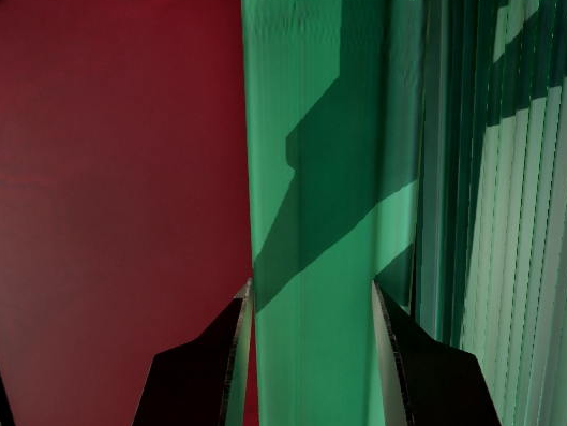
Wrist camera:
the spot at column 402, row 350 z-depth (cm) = 10.2
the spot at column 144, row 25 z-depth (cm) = 14.1
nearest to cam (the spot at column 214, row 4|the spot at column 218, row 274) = spot at column 214, row 4
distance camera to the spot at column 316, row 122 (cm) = 12.1
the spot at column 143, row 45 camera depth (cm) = 14.2
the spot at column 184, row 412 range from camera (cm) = 9.0
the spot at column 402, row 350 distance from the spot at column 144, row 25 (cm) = 8.3
